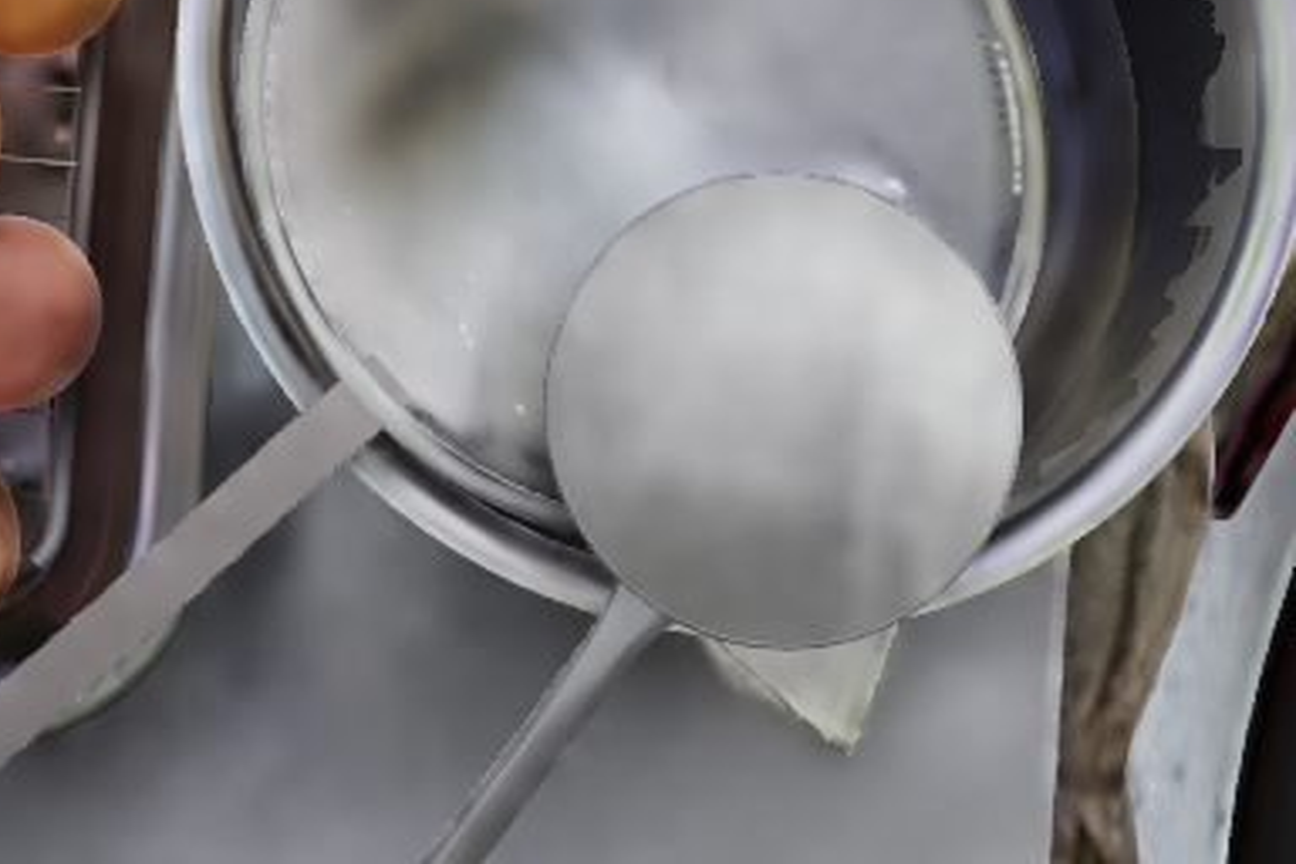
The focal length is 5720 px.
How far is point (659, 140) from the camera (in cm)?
107.1
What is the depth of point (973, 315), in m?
1.032
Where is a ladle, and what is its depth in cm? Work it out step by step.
Pixel: (720, 416)
Edges: (563, 503), (937, 596)
Size in the image = √((937 - 563)² + (596 - 503)²) = 385 px
Actual size ≈ 6.9 cm
Depth = focal length · actual size / size in the image = 5720 · 6.9 / 385 = 102.5 cm
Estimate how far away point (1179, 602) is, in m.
1.190
